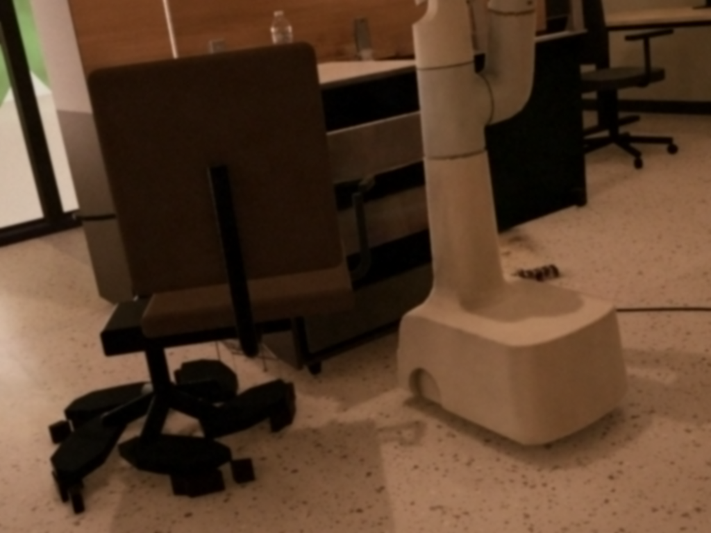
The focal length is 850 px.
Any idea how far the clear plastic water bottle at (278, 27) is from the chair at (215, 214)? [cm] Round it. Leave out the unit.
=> 129
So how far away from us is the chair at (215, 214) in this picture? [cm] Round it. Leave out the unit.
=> 161
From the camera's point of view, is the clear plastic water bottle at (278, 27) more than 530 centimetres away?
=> No.
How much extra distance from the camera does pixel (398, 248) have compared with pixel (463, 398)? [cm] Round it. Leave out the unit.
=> 85
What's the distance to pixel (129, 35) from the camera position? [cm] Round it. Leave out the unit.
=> 303
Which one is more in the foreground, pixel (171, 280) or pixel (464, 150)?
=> pixel (171, 280)
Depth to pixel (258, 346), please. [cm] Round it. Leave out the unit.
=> 169
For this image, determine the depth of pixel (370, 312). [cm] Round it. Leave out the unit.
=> 253
